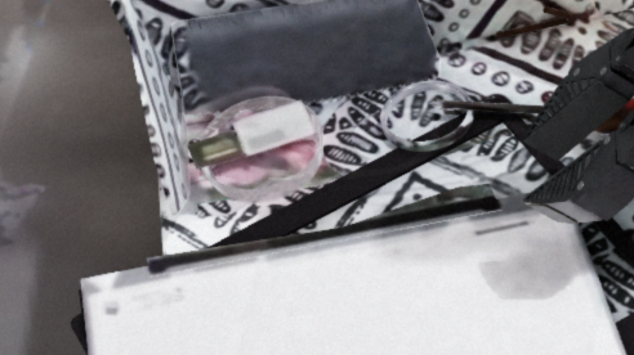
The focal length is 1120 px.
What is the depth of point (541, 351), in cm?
65.8
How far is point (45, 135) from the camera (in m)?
0.93
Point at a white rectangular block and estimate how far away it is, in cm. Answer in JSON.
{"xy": [284, 127], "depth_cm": 77.3}
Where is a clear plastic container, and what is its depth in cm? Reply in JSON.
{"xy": [271, 189], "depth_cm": 74.5}
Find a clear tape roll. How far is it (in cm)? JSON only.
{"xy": [425, 145], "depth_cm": 76.0}
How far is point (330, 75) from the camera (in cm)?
79.2
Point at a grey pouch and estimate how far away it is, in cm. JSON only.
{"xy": [294, 41], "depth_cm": 77.2}
